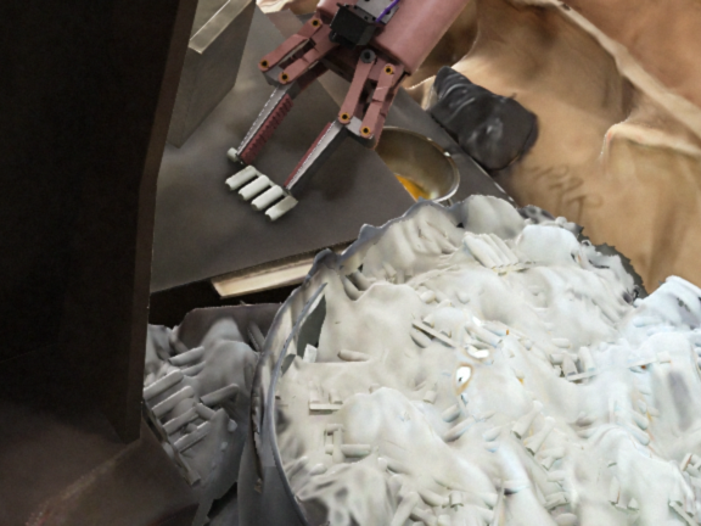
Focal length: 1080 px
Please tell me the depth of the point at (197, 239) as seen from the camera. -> ~0.757 m
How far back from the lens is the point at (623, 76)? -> ~0.996 m
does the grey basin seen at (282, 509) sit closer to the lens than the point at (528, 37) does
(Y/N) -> Y
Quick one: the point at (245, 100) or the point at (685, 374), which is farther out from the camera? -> the point at (245, 100)
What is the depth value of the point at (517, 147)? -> ~1.061 m
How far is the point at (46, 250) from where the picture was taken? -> ~0.599 m
